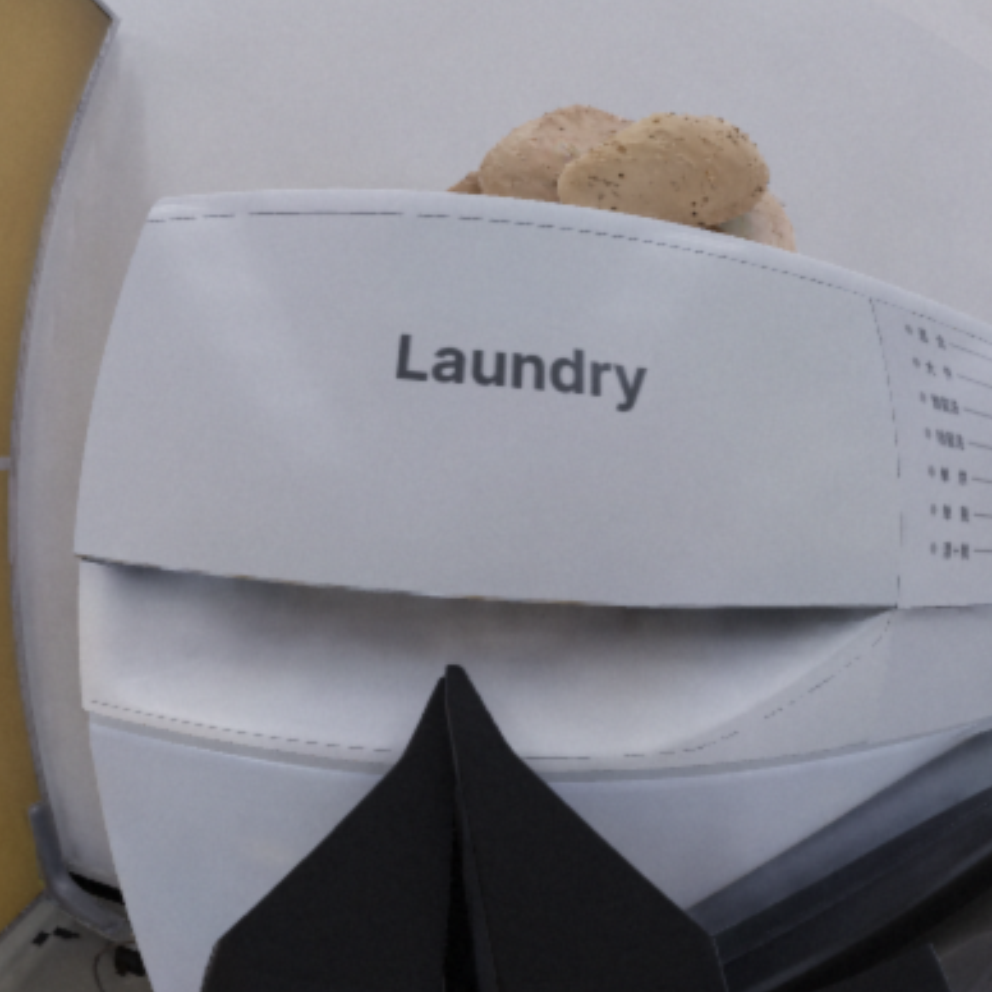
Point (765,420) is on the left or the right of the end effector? right
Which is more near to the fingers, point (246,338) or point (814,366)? point (246,338)
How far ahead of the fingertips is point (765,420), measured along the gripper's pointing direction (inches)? 1.2 inches
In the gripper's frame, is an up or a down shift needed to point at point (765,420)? up
